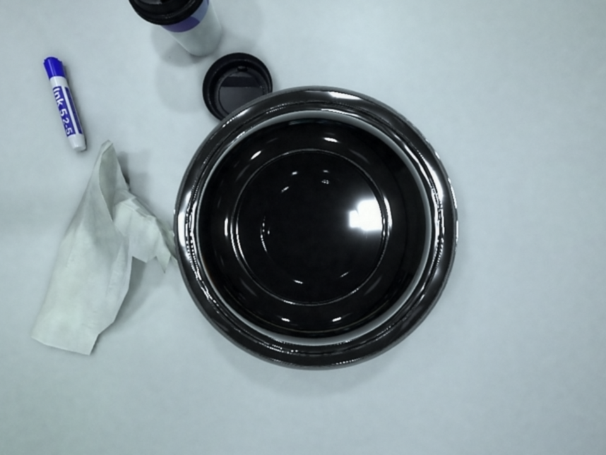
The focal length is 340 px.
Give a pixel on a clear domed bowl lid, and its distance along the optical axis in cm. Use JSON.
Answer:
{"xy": [307, 242], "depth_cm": 28.1}

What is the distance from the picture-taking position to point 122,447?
417mm

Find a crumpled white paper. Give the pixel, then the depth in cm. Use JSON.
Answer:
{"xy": [76, 290], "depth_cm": 40.5}

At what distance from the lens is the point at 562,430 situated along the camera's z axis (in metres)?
0.381

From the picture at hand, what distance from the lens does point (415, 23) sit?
39.6 centimetres

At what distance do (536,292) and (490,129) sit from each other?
187mm

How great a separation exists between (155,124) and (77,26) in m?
0.166

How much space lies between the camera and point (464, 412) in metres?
0.388

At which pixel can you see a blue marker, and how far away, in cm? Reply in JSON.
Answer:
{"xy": [75, 136], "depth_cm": 40.8}

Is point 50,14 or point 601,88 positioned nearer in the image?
point 601,88

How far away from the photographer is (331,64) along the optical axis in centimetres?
40.3

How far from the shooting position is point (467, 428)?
15.27 inches

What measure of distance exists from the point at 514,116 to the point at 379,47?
0.170 m

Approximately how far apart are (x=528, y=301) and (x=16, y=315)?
0.618 metres

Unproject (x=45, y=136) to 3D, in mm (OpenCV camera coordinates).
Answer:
(-330, -117, 429)

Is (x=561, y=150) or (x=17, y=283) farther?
(x=17, y=283)

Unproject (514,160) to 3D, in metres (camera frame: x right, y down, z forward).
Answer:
(0.234, -0.074, 0.387)

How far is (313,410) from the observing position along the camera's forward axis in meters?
0.401

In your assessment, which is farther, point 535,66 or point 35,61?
point 35,61

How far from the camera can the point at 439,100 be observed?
15.48 inches
